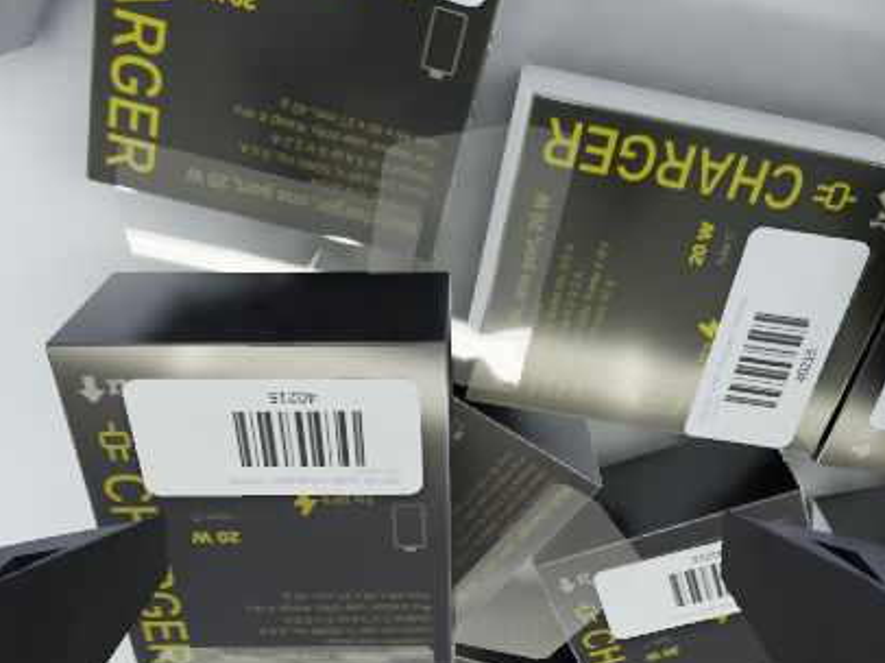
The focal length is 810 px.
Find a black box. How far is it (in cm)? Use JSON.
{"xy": [602, 317], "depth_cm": 18.4}
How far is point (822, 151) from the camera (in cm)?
16.7
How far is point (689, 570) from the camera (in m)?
0.222
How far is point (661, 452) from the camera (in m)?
0.241
